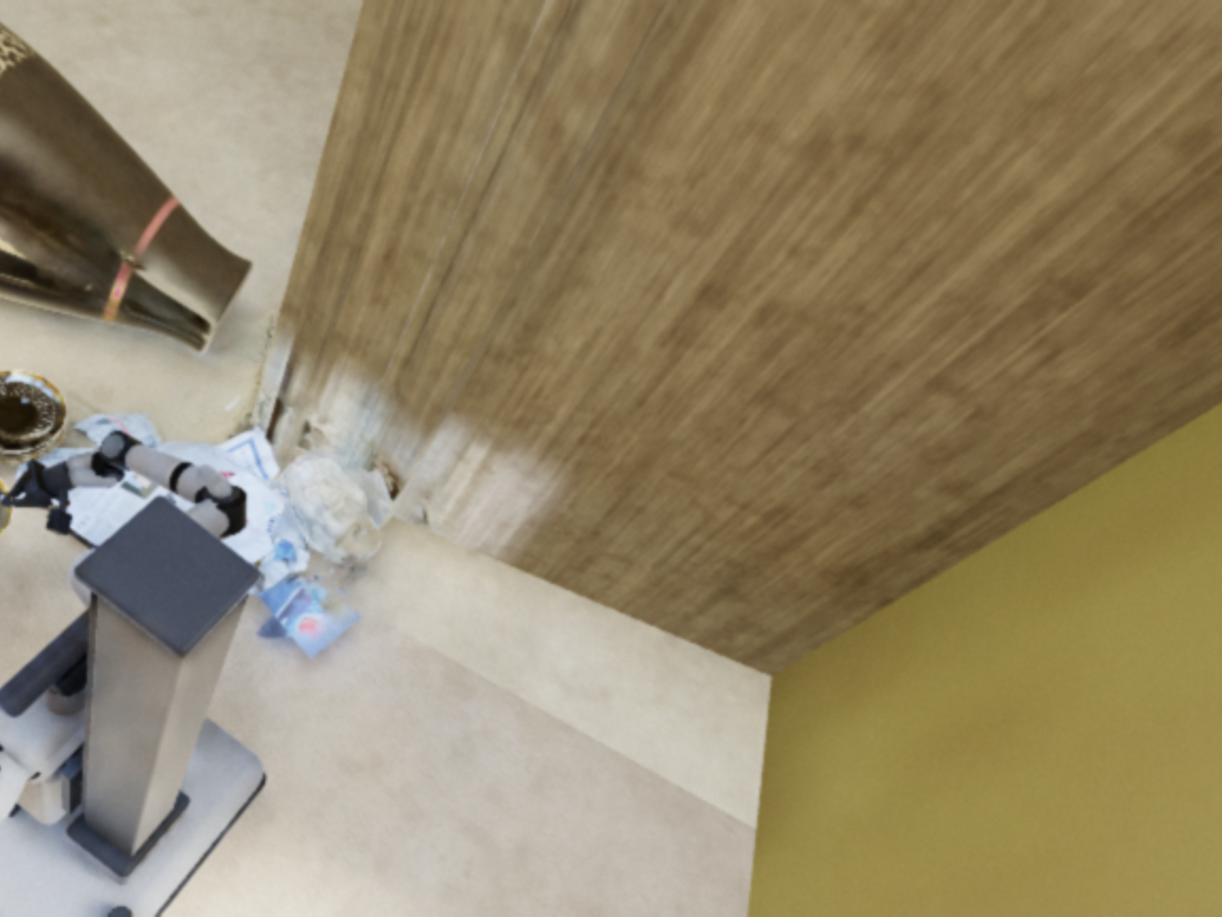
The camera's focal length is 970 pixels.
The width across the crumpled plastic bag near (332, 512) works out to 0.17 m.
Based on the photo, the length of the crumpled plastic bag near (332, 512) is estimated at 0.29 m.
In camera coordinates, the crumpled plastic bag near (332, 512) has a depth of 2.20 m.
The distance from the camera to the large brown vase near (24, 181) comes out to 2.06 m.
